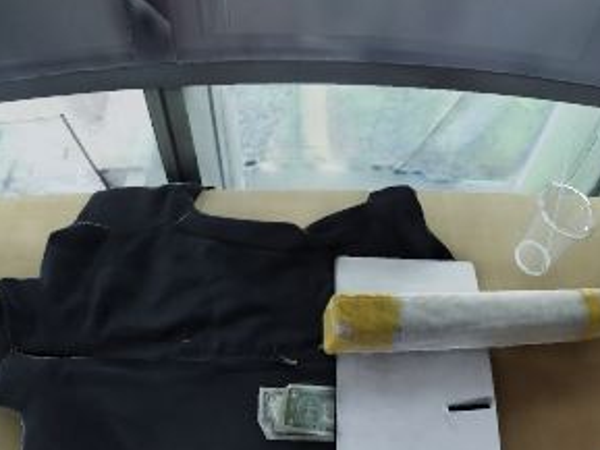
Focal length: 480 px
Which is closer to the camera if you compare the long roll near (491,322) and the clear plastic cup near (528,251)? The long roll.
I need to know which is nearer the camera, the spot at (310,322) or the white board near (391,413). The white board near (391,413) is closer.
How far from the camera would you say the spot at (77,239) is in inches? The depth is 24 in.
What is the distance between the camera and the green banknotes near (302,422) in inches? Roughly 20 in from the viewpoint.
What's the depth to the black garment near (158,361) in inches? Approximately 22 in.
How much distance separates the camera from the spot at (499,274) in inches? Its depth is about 26 in.
